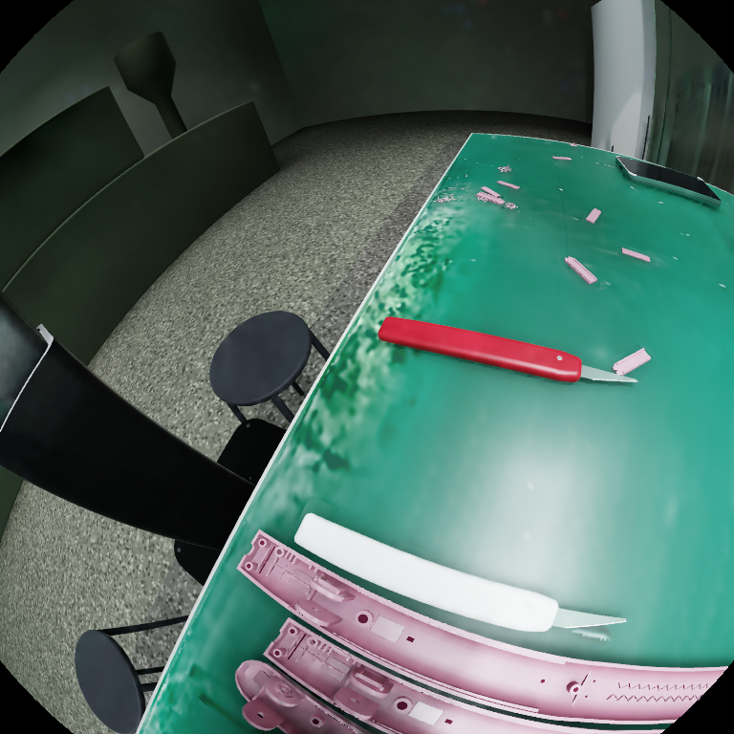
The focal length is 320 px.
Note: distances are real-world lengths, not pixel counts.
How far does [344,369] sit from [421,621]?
140mm

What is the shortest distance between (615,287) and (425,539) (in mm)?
209

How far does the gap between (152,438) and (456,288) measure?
360 mm

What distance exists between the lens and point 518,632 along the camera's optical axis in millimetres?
91

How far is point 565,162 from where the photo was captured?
0.311 metres

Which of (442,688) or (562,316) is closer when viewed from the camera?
(442,688)

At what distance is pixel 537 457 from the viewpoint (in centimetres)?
13.5

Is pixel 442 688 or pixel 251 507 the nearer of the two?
pixel 442 688

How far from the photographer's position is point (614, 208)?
0.772 ft

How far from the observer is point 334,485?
0.150 m

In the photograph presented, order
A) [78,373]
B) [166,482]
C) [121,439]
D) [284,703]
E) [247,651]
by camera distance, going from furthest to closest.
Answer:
[166,482] > [121,439] > [78,373] > [247,651] > [284,703]

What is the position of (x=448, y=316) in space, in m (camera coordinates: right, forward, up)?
(0.051, 0.197, 0.031)

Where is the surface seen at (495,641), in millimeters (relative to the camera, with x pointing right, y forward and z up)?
(48, 84, -103)

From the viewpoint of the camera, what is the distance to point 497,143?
0.377 m

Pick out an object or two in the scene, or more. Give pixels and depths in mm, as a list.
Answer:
- red handled craft knife [443, 341]: 176 mm
- round dark stool [120, 632]: 483 mm
- white handled craft knife [336, 542]: 126 mm
- pink rail [269, 685]: 79 mm

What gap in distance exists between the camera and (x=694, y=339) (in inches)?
5.48

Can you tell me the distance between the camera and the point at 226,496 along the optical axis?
0.451 meters

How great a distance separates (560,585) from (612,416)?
0.089 m
